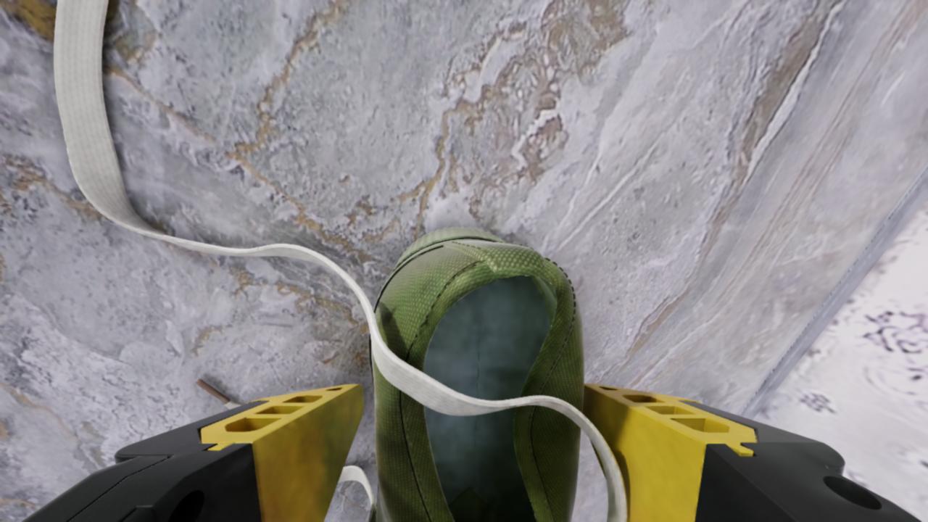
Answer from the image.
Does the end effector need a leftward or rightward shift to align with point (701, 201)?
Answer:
Hmm, right.
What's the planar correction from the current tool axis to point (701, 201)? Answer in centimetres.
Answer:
Go 10.7 centimetres right and 8.5 centimetres up.
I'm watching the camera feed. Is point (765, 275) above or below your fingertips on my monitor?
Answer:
In the image, point (765, 275) is above the fingertips.
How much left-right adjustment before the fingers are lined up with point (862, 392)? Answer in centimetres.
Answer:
23.5 centimetres right or so.
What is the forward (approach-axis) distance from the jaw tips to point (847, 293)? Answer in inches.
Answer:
Approx. 2.1 inches.
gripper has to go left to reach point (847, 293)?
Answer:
no
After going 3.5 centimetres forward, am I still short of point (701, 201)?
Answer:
no
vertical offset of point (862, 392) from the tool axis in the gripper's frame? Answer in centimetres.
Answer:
Go 2.5 centimetres down.
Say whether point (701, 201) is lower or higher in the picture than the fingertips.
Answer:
In the picture, point (701, 201) appears higher than the fingertips.
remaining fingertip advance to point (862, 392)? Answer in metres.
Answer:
Looks like 0.038 metres.
